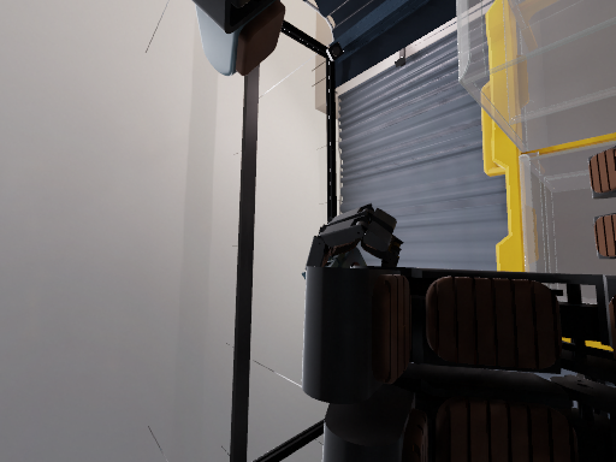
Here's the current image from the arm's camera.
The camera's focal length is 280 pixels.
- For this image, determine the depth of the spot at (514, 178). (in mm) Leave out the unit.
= 206
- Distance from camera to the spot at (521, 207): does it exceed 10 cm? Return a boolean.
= true
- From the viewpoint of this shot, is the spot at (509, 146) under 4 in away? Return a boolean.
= false
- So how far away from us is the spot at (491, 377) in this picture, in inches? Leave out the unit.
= 2.6
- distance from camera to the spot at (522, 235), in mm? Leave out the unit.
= 201
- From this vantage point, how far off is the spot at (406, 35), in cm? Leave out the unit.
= 138.5
